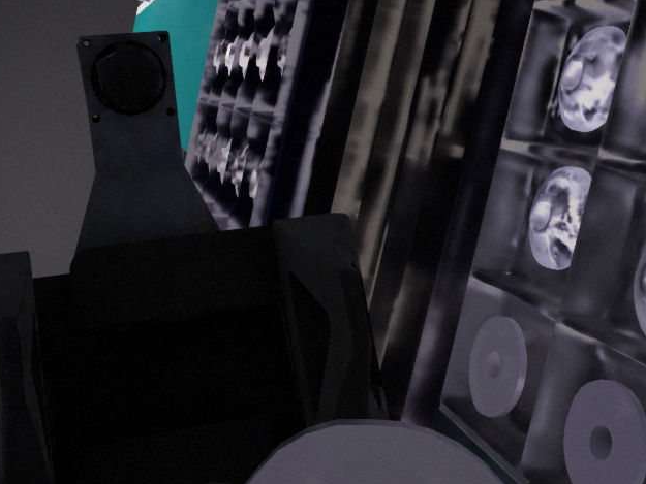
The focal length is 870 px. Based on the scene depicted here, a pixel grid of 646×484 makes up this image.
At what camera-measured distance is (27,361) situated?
14.7 cm

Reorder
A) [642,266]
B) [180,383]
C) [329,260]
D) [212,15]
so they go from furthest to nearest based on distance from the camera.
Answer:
[212,15] → [642,266] → [180,383] → [329,260]

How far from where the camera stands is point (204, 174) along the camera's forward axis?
624 mm

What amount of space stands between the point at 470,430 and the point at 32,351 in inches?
7.90

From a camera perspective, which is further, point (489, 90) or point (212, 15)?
point (212, 15)

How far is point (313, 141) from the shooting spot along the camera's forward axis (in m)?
0.41

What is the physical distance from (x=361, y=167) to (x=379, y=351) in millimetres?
94

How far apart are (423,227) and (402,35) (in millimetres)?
94

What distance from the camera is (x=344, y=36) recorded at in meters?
0.40

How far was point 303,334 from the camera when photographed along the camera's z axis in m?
0.21

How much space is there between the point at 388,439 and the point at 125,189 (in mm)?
166

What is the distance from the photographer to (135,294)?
217 millimetres

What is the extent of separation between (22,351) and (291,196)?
27.5cm

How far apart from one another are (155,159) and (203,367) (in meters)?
0.06

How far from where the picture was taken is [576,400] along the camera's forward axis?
278 mm

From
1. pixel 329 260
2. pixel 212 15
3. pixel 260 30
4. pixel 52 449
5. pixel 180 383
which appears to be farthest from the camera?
pixel 212 15

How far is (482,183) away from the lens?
0.43 metres

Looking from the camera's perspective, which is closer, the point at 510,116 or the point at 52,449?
the point at 52,449

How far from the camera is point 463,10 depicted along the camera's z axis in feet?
1.36

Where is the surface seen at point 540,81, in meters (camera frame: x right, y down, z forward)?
(0.086, -0.064, 0.342)

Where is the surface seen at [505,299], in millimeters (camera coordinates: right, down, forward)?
(74, 23, 351)

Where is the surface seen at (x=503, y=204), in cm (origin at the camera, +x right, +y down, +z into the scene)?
(7.3, -1.5, 34.8)

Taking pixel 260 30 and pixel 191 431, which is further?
pixel 260 30
